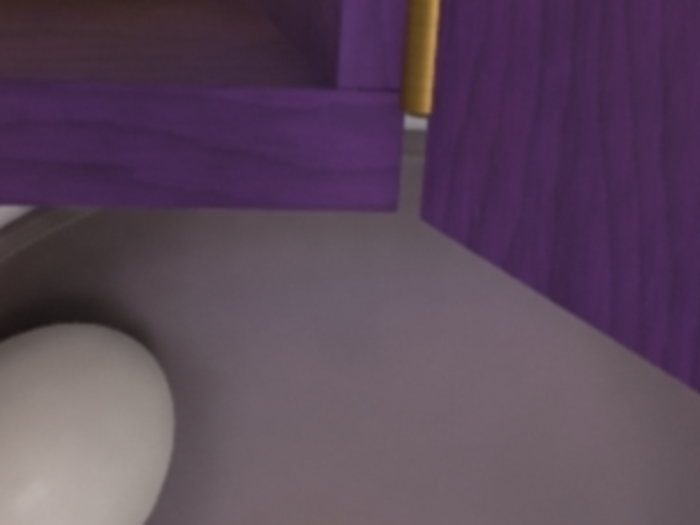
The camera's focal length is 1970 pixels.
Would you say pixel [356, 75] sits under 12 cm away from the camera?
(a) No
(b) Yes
a

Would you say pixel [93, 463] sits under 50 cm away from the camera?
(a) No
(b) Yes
b

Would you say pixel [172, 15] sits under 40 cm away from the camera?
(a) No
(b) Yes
b

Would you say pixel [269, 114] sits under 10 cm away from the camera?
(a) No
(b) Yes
a

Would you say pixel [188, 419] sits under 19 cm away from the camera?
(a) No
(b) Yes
a

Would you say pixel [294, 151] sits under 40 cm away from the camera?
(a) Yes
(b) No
a

